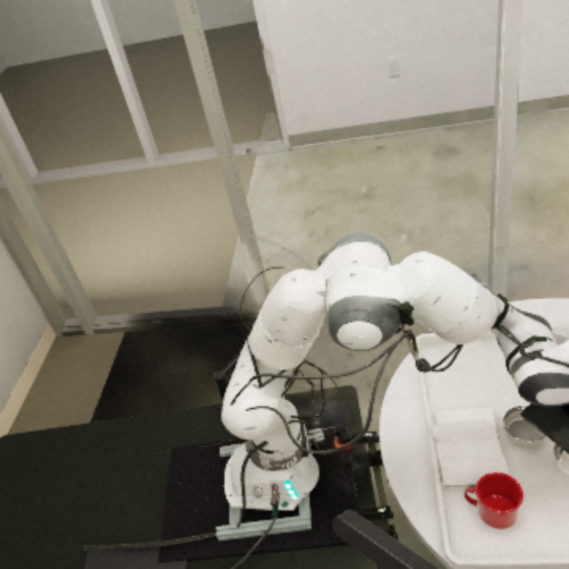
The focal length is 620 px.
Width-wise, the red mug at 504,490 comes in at 0.1 metres.
